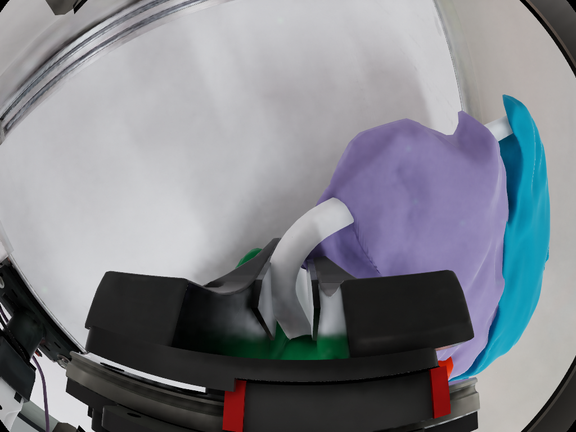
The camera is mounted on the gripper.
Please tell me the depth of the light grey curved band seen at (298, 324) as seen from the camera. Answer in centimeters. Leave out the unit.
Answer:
11.4
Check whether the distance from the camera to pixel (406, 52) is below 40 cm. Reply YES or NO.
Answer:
YES
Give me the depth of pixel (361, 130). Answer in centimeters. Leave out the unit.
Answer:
25.4
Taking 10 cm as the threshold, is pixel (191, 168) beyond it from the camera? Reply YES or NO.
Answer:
YES
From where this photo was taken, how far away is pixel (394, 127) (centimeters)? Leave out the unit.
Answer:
8.9
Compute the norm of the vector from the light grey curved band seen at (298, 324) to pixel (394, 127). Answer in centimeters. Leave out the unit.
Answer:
10.1
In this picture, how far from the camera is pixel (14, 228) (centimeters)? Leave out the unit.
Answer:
17.5
